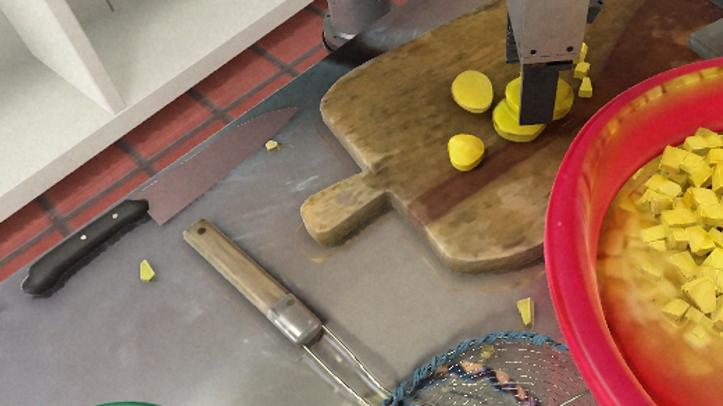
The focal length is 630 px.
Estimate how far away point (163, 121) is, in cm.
199.6
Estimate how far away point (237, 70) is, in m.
2.131
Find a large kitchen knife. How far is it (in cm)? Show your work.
Location: (173, 185)
Opposite edges: (22, 290), (294, 113)
Size in pixels = √((294 - 22)² + (290 - 113)²) = 325 px
True size ≈ 30.4 cm
Depth = focal length · true size / size in pixels = 630 · 30.4 / 325 = 58.9 cm
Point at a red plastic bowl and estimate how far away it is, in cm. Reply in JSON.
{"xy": [586, 192], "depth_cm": 46.2}
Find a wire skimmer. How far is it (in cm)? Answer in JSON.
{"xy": [255, 288], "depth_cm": 53.9}
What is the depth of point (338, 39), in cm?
102.2
